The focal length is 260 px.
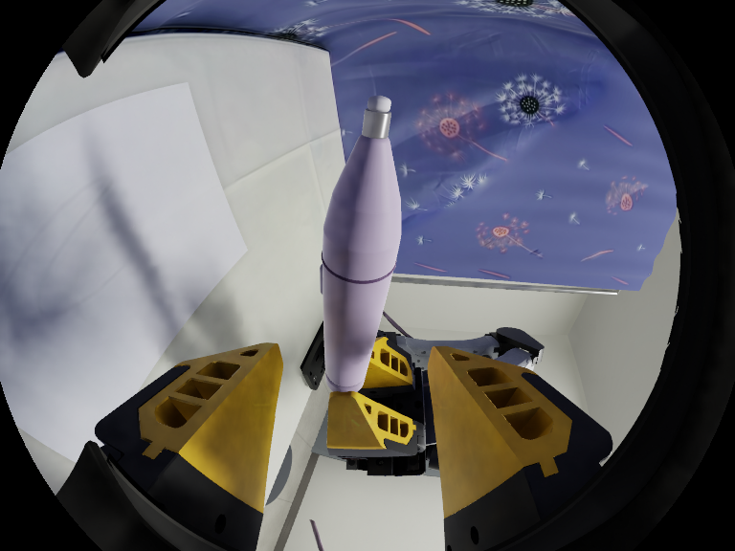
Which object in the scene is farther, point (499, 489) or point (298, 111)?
point (298, 111)

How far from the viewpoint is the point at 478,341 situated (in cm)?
45.9

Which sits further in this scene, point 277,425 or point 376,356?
point 277,425

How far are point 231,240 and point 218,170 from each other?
79 mm

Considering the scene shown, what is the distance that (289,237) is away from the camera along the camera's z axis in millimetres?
391

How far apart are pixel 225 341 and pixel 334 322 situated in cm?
24.2

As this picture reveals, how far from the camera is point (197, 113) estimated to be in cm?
18.8

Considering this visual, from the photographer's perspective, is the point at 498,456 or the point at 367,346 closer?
the point at 498,456

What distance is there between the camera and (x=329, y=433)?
5.02 inches

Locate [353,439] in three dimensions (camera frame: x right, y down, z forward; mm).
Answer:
(-8, 89, 124)

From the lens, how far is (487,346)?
17.23 inches

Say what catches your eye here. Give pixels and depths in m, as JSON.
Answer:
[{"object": "light purple tapered cylinder", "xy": [348, 319], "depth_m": 0.082}]

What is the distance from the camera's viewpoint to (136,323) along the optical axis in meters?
0.153

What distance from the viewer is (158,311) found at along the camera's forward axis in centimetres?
17.6

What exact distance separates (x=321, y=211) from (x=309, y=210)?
0.048 meters

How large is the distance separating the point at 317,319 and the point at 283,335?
121 mm

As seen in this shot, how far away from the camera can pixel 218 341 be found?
0.254 meters

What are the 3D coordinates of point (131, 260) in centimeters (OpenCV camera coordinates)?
(-18.5, -1.2, 14.8)
